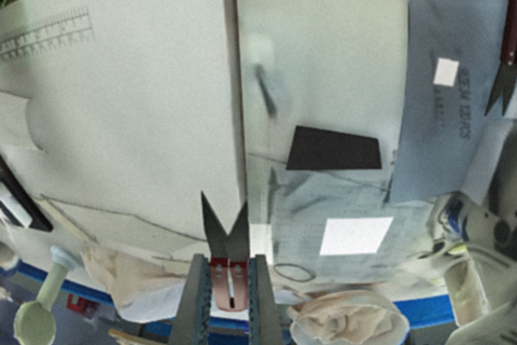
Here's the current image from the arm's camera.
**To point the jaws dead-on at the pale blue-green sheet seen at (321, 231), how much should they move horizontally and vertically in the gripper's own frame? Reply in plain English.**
The gripper should go 0.08 m right and 0.07 m down.

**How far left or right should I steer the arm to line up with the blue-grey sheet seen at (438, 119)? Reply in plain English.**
Maybe 0.14 m right.

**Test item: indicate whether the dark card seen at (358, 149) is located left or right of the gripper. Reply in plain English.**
The dark card seen at (358, 149)? right.

